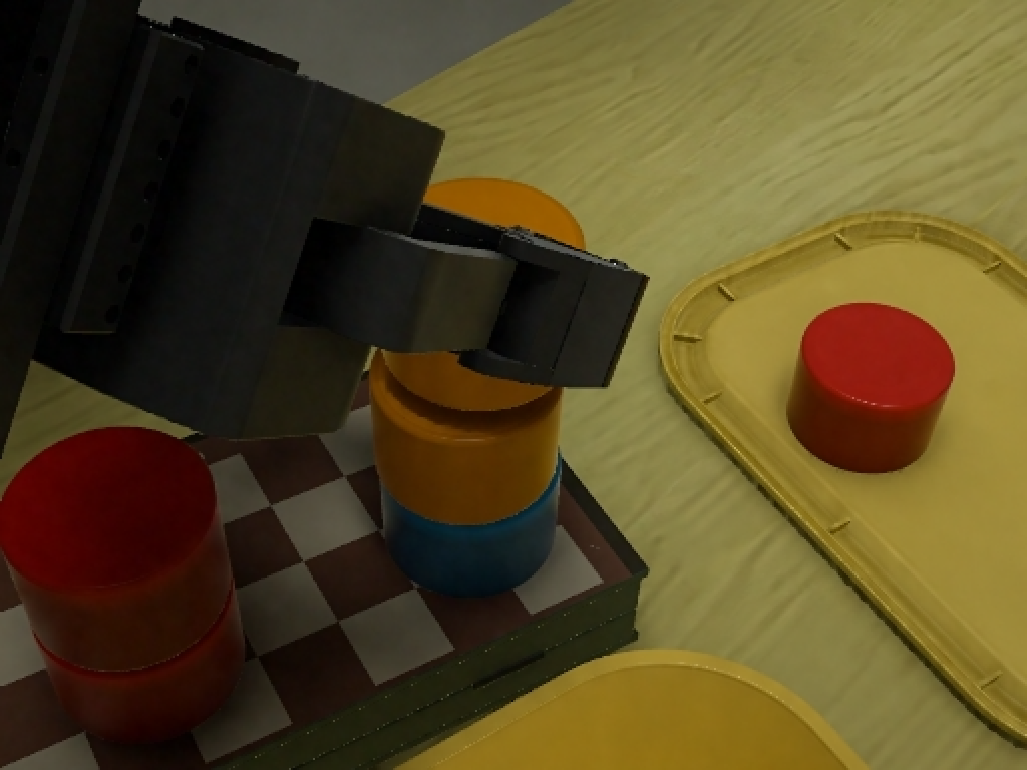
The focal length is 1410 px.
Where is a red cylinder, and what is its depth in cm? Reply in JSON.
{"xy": [849, 400], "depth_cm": 48.6}
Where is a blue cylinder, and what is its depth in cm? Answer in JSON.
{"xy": [452, 560], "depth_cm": 41.2}
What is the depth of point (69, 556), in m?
0.343
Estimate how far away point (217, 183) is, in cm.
20.2
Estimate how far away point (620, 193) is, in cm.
62.9
